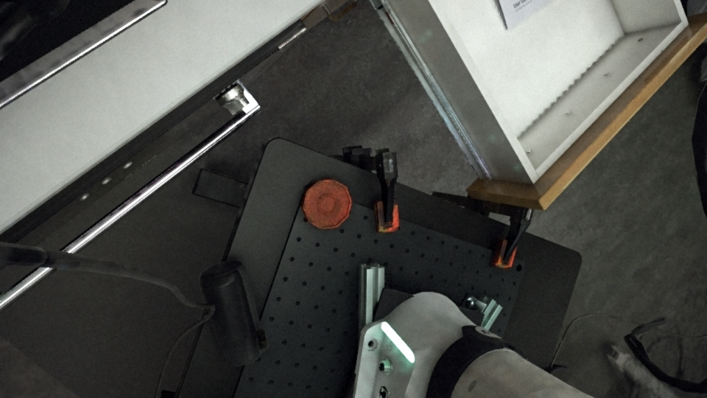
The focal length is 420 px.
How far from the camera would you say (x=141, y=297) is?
45.51 inches

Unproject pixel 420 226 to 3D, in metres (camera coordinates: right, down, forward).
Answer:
(0.094, 0.038, 0.585)

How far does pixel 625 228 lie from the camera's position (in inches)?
73.02

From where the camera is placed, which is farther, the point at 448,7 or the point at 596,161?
the point at 596,161

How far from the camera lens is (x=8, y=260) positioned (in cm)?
8.6

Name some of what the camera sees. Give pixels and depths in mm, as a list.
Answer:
- open drawer (496, 79): 648 mm
- orange round lid (333, 206): 525 mm
- knob (233, 96): 526 mm
- black cylinder (240, 327): 462 mm
- silver bar handle (252, 110): 640 mm

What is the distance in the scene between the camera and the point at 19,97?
0.989ft

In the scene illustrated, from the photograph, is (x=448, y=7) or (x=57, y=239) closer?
(x=448, y=7)

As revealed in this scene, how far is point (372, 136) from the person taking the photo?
1.357m

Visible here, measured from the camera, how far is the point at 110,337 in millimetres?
1138

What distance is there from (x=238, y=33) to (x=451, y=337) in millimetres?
377

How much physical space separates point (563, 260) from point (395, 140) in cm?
77.0

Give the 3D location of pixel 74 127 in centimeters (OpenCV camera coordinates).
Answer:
(-20.7, -5.3, 31.6)

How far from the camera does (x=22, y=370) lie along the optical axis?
1073 millimetres

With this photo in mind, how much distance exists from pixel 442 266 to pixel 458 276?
33 mm

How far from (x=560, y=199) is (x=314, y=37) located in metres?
1.151

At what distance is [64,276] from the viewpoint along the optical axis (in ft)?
3.556

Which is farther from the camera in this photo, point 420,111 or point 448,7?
point 420,111
